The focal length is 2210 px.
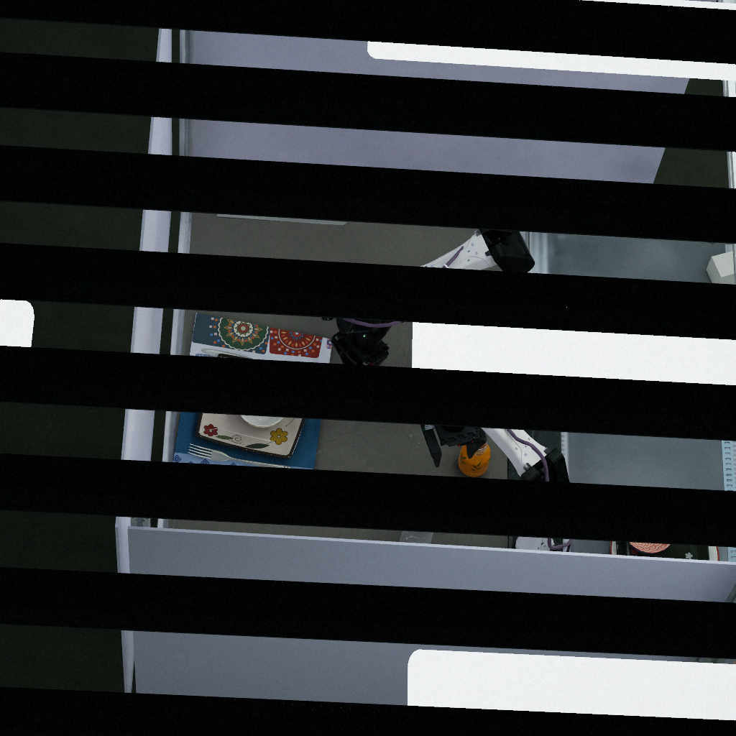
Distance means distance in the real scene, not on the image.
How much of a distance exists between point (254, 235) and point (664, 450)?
1028mm

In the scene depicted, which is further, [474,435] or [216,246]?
[216,246]

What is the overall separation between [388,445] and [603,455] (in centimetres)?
46.4

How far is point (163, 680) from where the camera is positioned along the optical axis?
166.80 inches

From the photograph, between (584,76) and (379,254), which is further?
(379,254)

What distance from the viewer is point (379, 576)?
3.740 meters

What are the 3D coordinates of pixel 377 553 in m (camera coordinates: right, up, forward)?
(0.016, -0.307, 3.654)

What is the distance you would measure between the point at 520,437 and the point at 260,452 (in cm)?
69.4

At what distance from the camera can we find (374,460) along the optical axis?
4710 mm

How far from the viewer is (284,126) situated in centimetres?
477.5

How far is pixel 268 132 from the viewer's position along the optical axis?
479.9 centimetres

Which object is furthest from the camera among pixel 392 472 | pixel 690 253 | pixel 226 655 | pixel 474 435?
pixel 690 253

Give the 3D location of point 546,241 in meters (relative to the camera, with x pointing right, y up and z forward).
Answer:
(0.404, 0.285, 4.996)

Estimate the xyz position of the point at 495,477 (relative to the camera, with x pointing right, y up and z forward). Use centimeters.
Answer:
(27.2, -23.4, 471.2)

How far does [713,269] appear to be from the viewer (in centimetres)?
495.0

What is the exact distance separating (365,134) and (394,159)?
4.54 inches

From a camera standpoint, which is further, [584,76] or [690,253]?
[690,253]

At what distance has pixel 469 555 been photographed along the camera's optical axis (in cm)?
364.7

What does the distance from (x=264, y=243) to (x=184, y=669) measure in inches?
45.19

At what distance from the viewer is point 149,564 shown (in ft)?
12.229

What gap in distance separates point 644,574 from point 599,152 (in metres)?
1.400

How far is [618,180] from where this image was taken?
4.926 metres

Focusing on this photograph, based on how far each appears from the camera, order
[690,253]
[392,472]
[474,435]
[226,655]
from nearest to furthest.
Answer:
[226,655]
[474,435]
[392,472]
[690,253]
